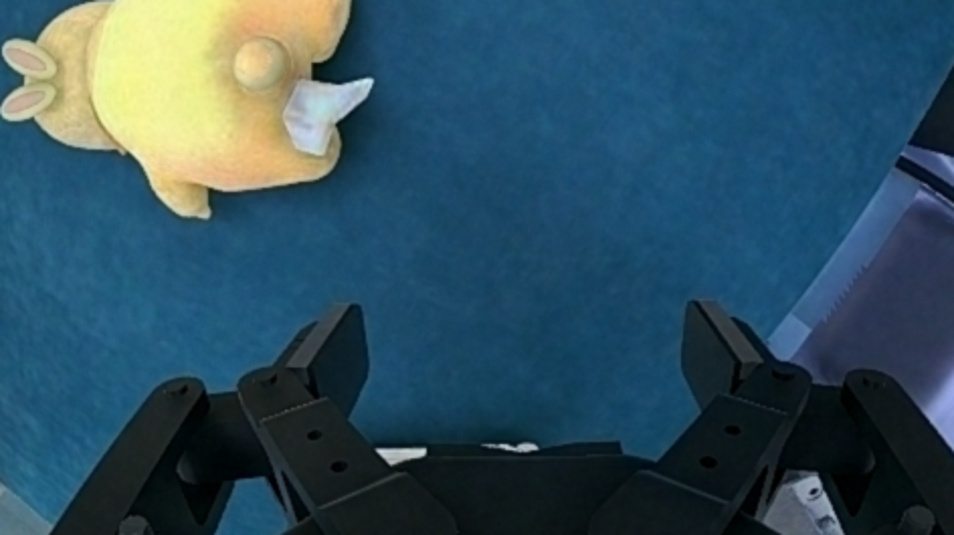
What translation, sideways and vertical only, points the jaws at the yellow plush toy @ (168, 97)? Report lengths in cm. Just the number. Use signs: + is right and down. [-16, -7]
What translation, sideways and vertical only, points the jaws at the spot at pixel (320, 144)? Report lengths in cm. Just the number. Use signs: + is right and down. [-10, -4]
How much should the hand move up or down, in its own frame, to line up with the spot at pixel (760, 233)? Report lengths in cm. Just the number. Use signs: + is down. 3
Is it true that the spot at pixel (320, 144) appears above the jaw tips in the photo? yes
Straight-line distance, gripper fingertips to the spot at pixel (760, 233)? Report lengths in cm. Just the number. 24
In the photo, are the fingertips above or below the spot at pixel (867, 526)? above
